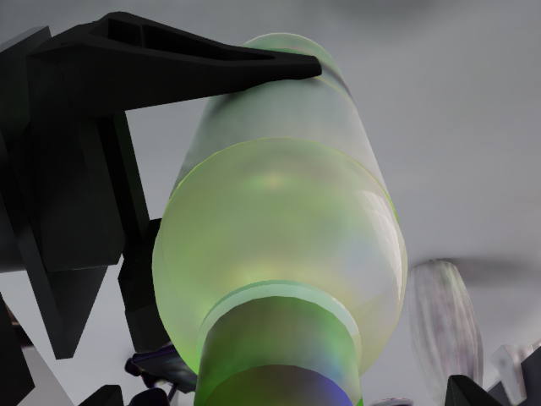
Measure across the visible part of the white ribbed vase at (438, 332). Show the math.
Actual span ~ 6.0 cm
Endpoints: (410, 341), (476, 321)
Span in the image = sqrt((476 - 410)**2 + (341 - 321)**2) = 69 px
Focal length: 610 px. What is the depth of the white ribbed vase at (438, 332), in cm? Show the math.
Depth = focal length * actual span / span in the image = 610 * 6.0 / 69 = 53.0 cm
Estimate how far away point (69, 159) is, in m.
0.18
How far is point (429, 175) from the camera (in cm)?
45.8
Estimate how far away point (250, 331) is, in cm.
10.5
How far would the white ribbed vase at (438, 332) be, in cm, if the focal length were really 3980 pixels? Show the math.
Depth = focal length * actual span / span in the image = 3980 * 6.0 / 69 = 346.1 cm
